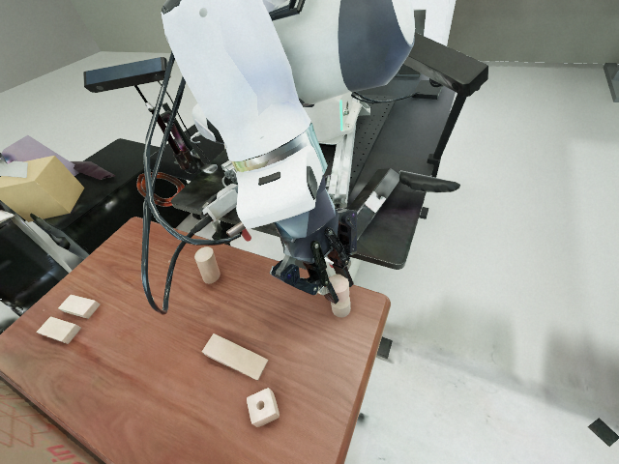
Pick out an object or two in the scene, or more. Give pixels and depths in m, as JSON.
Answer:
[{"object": "yellow cube", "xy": [48, 186], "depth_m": 1.196}, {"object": "short wooden cylinder", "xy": [343, 294], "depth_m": 0.381}, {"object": "wooden cube", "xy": [255, 405], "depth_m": 0.344}, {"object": "long wooden block", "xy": [223, 348], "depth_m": 0.409}]

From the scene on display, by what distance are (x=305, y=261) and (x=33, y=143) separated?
166.3 cm

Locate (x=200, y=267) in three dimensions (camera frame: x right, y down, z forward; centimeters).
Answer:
(-18.2, 5.9, 47.6)

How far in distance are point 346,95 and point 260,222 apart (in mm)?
627

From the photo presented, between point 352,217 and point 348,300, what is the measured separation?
129mm

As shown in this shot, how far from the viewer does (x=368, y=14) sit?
0.716ft

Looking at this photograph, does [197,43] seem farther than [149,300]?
No

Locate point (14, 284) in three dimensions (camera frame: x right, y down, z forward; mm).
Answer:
(-1234, 221, 1194)

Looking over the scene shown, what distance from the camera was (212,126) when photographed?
71.9 cm

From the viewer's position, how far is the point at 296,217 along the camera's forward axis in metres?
0.295

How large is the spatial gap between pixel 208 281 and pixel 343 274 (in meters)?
0.255

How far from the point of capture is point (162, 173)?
136.2 centimetres

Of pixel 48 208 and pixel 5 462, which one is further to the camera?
pixel 48 208

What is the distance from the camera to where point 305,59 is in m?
0.258

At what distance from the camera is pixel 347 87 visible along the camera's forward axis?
0.274 metres

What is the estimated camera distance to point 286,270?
31.7 centimetres

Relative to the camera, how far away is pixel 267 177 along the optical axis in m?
0.242

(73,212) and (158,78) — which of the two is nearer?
(158,78)
